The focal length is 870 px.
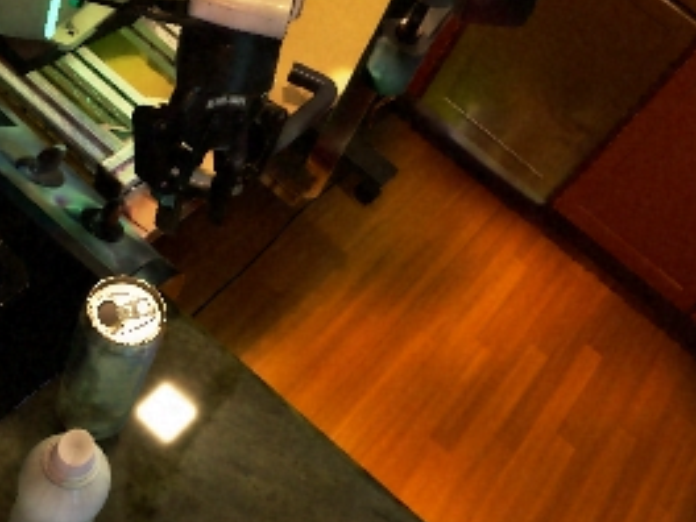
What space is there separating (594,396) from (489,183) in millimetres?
675

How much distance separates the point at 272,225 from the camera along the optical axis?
210.8 cm

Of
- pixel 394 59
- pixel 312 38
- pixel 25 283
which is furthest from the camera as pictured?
pixel 312 38

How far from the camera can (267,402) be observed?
74.1 centimetres

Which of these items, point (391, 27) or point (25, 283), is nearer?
point (391, 27)

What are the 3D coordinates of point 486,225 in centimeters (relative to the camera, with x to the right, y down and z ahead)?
(36.8, -9.1, 240.8)

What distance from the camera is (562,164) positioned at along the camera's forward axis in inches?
89.86

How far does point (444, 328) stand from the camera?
83.92 inches

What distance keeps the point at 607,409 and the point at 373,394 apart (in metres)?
0.638

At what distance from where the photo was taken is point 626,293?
8.093 feet

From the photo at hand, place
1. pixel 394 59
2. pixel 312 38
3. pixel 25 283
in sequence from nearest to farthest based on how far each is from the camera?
pixel 394 59 → pixel 25 283 → pixel 312 38

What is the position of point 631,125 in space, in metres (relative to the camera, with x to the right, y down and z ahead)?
(0.652, -0.309, 2.137)

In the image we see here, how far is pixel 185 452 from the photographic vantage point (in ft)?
2.239

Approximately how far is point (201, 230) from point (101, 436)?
1.389 metres

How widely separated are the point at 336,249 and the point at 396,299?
0.192 m

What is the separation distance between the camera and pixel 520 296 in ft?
7.544

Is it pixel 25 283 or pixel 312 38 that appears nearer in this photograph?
pixel 25 283

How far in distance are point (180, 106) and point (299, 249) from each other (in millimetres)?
1474

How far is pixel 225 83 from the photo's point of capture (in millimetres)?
617

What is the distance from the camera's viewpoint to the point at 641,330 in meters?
2.404

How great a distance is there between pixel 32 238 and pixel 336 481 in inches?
13.30

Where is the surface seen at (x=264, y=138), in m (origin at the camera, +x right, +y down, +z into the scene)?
(-0.068, -0.098, 0.708)

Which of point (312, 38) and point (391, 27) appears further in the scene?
point (312, 38)
